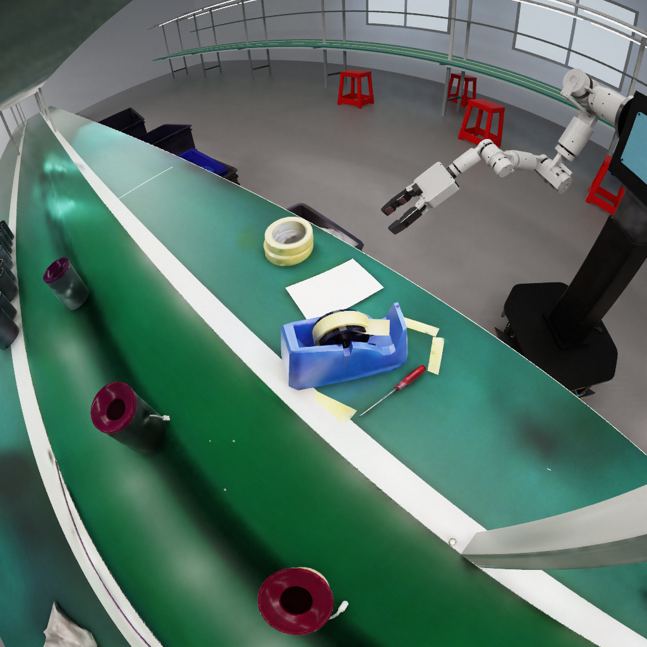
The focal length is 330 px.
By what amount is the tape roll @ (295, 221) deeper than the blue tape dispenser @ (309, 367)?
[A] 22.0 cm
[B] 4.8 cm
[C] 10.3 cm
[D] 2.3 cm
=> A
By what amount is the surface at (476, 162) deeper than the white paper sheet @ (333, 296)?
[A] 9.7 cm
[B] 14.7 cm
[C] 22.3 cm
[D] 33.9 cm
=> D
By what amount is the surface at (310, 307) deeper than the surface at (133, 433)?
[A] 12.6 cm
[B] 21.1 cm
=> B
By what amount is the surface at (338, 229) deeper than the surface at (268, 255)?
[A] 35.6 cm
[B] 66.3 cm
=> B
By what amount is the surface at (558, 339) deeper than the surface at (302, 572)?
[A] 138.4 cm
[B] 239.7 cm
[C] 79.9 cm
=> C
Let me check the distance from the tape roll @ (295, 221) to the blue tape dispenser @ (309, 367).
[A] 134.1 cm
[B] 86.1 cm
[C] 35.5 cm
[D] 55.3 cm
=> C
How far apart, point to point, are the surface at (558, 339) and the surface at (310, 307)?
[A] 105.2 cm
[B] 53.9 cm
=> A
